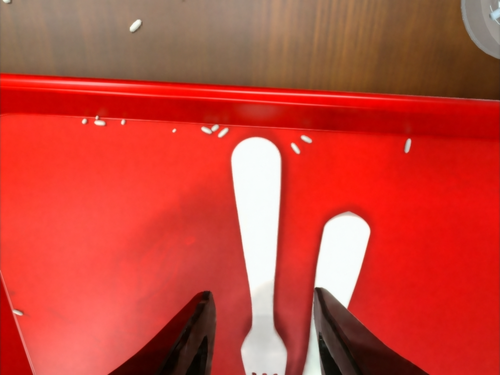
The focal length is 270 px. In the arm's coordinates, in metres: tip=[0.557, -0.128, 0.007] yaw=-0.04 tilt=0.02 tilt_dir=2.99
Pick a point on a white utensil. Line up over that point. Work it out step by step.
White utensil: pixel (264, 212)
Going straight down, the gripper lands at: (261, 239)
Gap right in the image: about 0.001 m
Gap up in the image: about 0.015 m
Image right, in the arm's axes = (cos(yaw), sin(yaw)) = (cos(-0.04), sin(-0.04)) = (0.999, -0.040)
Image up, in the arm's axes = (-sin(yaw), cos(yaw)) = (0.040, 0.999)
Move = gap right * image right + gap up * image up = 0.001 * (0.999, -0.040) + 0.015 * (0.040, 0.999) = (0.002, 0.015) m
New position = tip + move = (0.557, -0.128) + (0.002, 0.015) = (0.559, -0.113) m
Distance to move = sqrt(0.002^2 + 0.015^2) = 0.015 m
Lined up to begin with (within 0.02 m)? 0.015 < 0.02, so yes
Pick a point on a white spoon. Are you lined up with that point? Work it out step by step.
White spoon: pixel (331, 275)
Going straight down, the gripper lands at: (261, 239)
Gap right in the image: about 0.033 m
Gap up in the image: about -0.020 m
Image right, in the arm's axes = (cos(yaw), sin(yaw)) = (cos(-0.04), sin(-0.04)) = (0.999, -0.040)
Image up, in the arm's axes = (-sin(yaw), cos(yaw)) = (0.040, 0.999)
Move = gap right * image right + gap up * image up = 0.033 * (0.999, -0.040) + (-0.020) * (0.040, 0.999) = (0.032, -0.021) m
New position = tip + move = (0.557, -0.128) + (0.032, -0.021) = (0.589, -0.149) m
Distance to move = sqrt(0.032^2 + (-0.021)^2) = 0.038 m
Lined up (within 0.02 m)? 0.038 >= 0.02, so no
